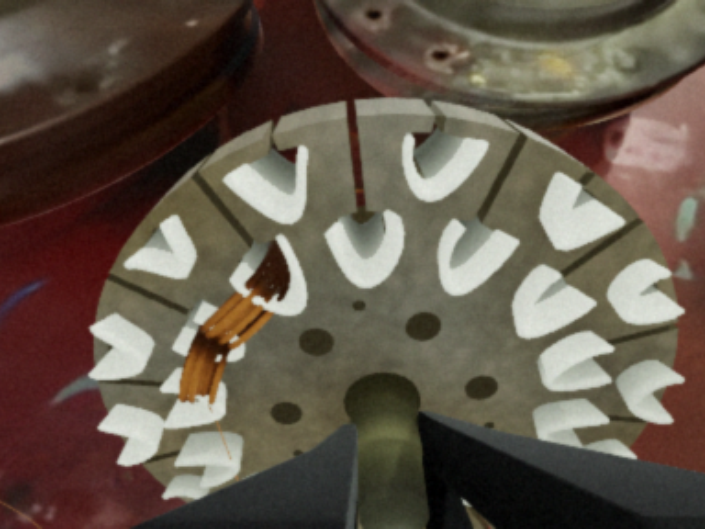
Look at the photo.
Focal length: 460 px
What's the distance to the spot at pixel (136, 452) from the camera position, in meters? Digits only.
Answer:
0.115
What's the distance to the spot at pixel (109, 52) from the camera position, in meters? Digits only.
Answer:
0.160
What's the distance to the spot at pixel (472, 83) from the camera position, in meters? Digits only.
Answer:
0.198
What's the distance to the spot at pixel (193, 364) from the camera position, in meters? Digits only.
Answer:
0.098
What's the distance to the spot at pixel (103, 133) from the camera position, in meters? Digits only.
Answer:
0.161
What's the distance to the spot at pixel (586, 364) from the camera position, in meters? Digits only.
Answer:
0.107
